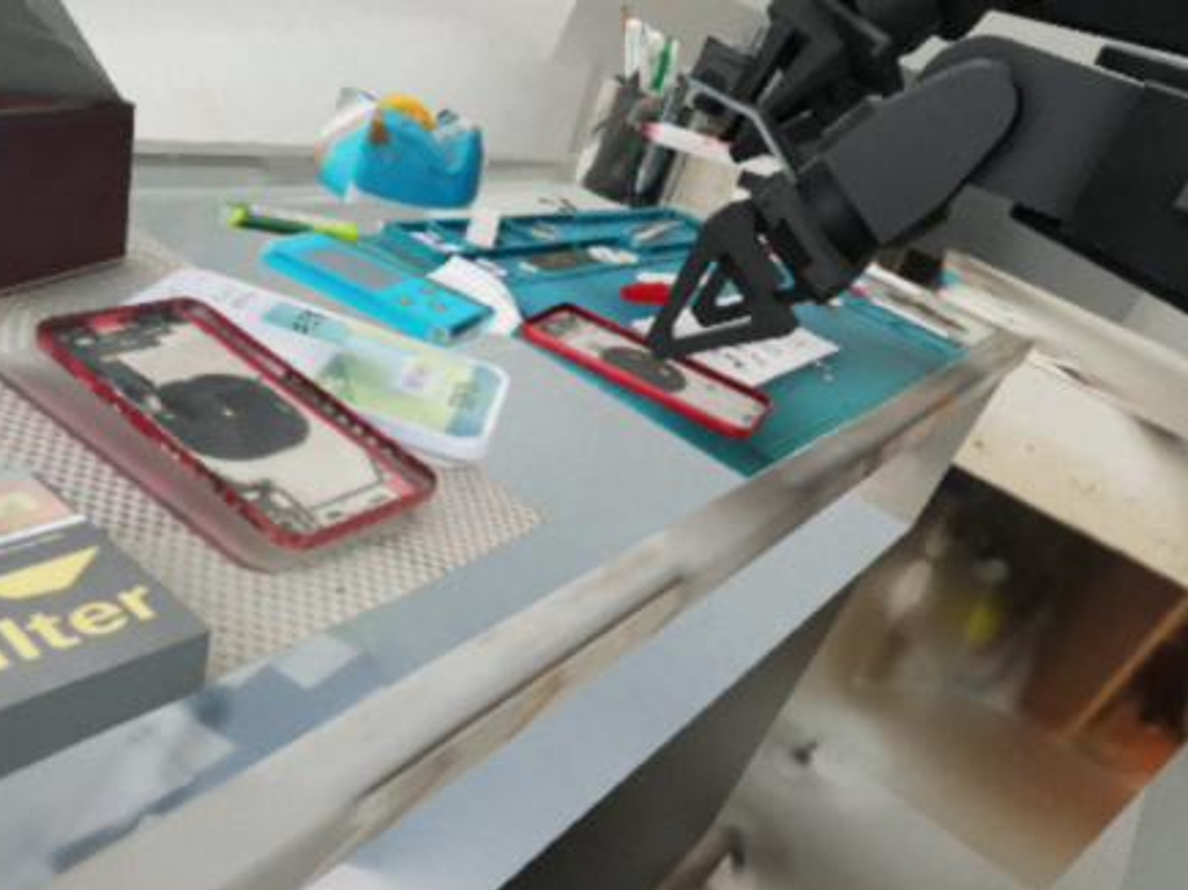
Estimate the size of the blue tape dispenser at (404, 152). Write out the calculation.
Physical size: about 12.0 cm
Endpoints: (320, 143), (482, 161)
Apparent size = sqrt((482 - 320)^2 + (161 - 143)^2) = 163 px
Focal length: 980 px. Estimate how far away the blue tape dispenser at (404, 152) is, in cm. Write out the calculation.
Depth = focal length * physical size / apparent size = 980 * 12.0 / 163 = 72.1 cm
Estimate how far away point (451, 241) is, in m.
0.658
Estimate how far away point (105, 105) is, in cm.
43.2
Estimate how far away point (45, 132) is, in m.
0.405
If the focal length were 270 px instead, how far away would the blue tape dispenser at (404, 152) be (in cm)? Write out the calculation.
Depth = focal length * physical size / apparent size = 270 * 12.0 / 163 = 19.9 cm
